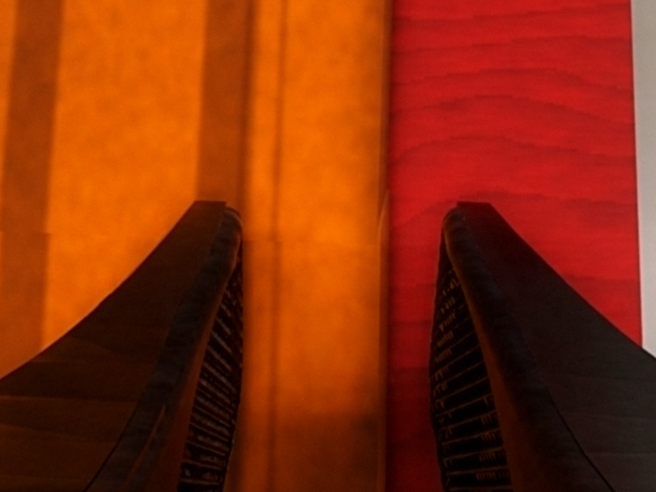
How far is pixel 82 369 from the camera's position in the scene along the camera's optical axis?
0.09 meters

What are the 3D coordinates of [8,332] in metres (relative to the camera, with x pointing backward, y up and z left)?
(-0.140, -0.011, 0.042)

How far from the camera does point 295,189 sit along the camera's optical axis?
0.468 ft

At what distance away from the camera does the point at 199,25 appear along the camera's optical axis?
146 mm

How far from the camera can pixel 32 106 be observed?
0.14 meters

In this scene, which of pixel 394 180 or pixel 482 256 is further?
pixel 394 180

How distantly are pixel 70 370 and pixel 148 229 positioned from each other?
0.06 meters

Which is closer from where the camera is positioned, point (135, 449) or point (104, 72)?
point (135, 449)

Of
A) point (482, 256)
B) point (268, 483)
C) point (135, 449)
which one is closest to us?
point (135, 449)

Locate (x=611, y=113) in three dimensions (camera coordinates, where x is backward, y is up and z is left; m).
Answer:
(-0.149, 0.018, -0.039)

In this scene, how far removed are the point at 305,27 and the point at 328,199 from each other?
0.080 feet

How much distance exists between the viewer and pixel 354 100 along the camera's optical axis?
0.14m

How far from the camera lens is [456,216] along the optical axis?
0.12m

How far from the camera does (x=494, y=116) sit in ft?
0.49

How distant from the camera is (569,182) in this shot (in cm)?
14.7

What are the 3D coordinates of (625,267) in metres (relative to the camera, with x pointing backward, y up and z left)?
(-0.146, -0.003, -0.040)

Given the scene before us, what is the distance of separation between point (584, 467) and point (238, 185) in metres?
0.08

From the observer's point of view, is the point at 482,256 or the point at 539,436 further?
the point at 482,256

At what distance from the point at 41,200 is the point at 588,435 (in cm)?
9.0

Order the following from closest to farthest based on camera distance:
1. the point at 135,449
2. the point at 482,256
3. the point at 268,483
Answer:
the point at 135,449 → the point at 482,256 → the point at 268,483

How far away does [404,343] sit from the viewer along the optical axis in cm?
14.4

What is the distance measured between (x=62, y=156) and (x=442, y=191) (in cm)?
5.2

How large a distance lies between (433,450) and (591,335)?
5.3cm
